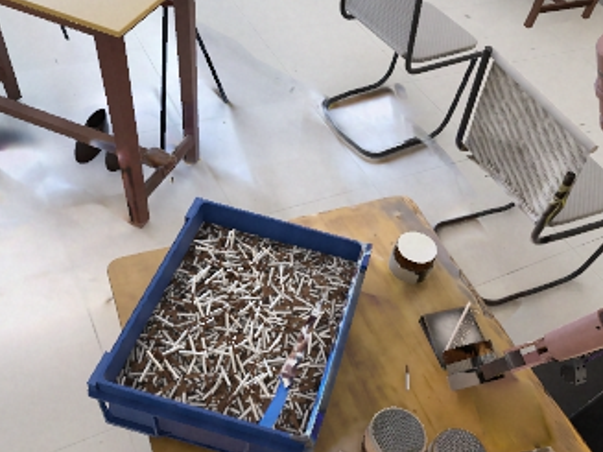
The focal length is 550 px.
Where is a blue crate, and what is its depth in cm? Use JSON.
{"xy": [205, 425], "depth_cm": 69.6}
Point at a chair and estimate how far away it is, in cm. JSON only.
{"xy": [537, 163], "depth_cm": 154.0}
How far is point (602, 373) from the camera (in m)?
1.514
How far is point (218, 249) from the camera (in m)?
0.887
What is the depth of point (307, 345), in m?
0.799
